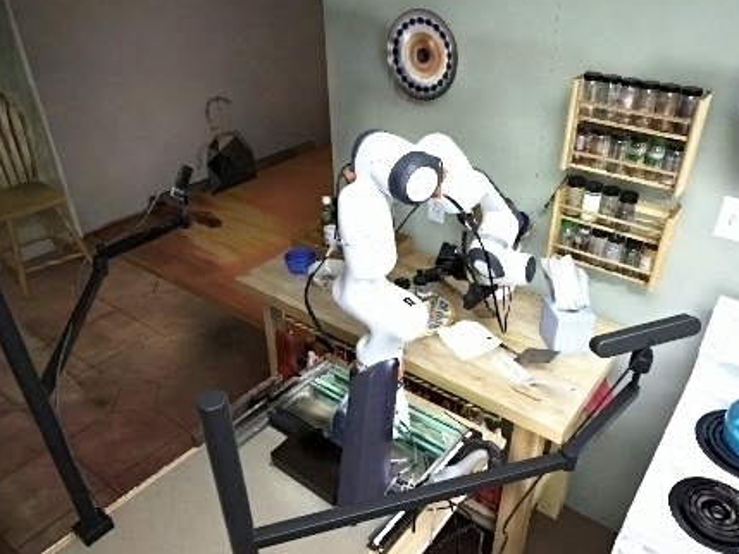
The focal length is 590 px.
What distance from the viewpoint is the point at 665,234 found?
1480 mm

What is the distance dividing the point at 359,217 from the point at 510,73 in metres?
0.826

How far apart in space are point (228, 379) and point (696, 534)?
7.528 ft

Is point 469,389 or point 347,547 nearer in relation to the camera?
point 347,547

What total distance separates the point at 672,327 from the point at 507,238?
0.581 meters

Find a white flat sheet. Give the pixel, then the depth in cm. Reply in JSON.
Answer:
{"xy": [469, 344], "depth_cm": 170.7}

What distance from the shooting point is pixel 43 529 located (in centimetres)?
230.6

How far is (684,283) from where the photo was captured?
1601 mm

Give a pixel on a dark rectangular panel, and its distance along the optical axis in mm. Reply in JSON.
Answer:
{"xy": [374, 468], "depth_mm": 1240}

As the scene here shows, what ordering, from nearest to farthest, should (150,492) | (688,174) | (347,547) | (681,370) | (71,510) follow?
(347,547), (150,492), (688,174), (681,370), (71,510)

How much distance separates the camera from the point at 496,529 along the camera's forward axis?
1800mm

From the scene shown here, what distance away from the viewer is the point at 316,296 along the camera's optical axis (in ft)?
6.387

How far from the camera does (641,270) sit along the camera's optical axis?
1.578 m

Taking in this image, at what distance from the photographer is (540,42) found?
158.9 centimetres

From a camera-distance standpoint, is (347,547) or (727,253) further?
(727,253)

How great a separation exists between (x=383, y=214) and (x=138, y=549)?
0.843 metres

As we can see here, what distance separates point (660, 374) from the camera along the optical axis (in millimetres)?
1769

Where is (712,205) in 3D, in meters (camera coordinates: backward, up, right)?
(-1.470, 0.187, 0.894)

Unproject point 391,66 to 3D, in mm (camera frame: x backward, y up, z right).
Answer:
(-1895, 667, 76)

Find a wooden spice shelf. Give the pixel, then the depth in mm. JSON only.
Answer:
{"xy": [695, 141], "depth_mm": 1385}
